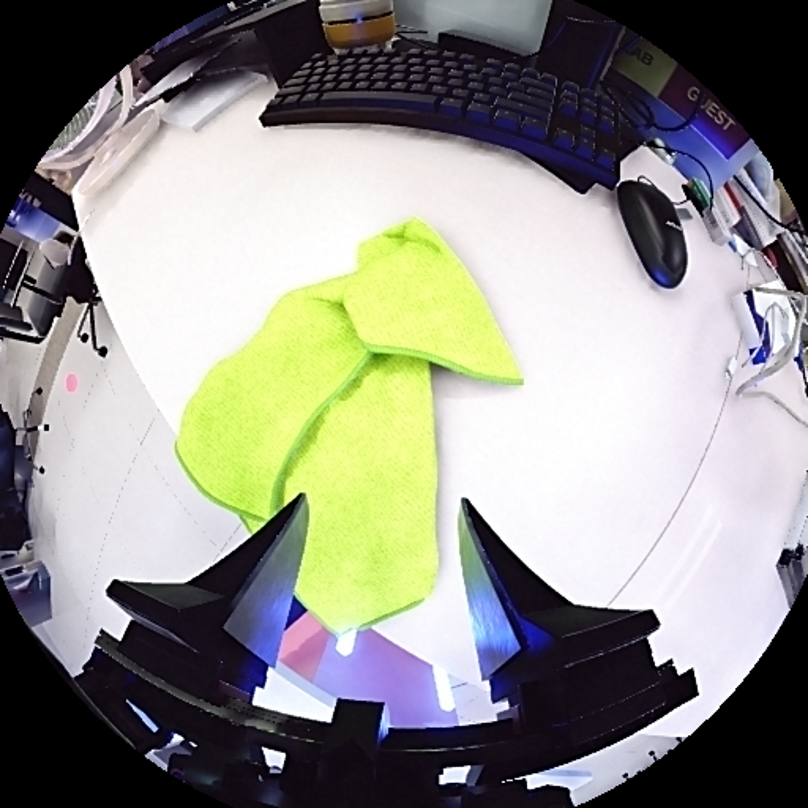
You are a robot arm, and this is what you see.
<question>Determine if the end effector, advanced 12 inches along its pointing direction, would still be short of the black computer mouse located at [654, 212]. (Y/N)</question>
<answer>N</answer>
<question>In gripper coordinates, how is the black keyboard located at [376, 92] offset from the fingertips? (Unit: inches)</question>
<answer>left: 0.8 inches, up: 10.2 inches and forward: 7.6 inches</answer>
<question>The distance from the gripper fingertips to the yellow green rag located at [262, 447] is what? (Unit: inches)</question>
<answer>roughly 3.8 inches</answer>
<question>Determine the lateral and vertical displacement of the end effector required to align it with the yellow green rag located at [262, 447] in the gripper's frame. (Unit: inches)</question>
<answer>left: 3.1 inches and down: 0.5 inches</answer>
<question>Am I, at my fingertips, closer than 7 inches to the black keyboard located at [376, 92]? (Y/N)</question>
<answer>N</answer>
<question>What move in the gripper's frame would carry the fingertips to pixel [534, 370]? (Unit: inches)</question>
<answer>right: 3.5 inches, up: 1.0 inches and forward: 3.3 inches</answer>
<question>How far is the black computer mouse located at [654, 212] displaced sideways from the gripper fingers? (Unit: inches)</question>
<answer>right: 8.1 inches</answer>
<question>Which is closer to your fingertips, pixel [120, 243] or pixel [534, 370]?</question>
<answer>pixel [534, 370]</answer>
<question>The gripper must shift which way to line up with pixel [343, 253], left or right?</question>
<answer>left</answer>
